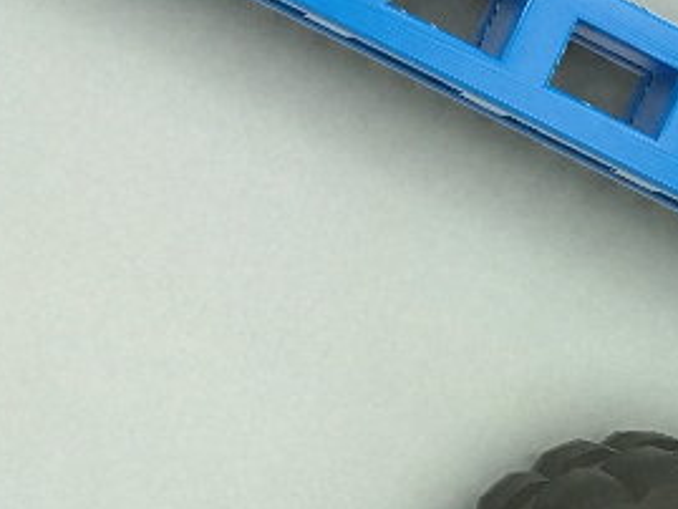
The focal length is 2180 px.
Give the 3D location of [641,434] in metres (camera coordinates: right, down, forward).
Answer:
(0.020, 0.012, 0.145)

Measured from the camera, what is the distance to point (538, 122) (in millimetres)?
138

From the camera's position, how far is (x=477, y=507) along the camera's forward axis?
0.477ft

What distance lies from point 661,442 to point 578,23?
2.8 centimetres

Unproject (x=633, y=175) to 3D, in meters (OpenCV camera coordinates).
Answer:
(0.019, -0.005, 0.140)

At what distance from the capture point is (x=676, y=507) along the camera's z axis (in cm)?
13.6

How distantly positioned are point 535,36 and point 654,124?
10 mm

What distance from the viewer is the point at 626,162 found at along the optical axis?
0.140 metres

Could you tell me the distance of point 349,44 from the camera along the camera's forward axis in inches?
5.53

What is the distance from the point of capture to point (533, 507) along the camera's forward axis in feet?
0.458

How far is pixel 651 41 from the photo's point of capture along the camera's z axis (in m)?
0.139

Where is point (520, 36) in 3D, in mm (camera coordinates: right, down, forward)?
(11, -14, 137)

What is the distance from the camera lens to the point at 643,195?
0.485ft

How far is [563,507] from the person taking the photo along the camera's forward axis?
0.446 ft
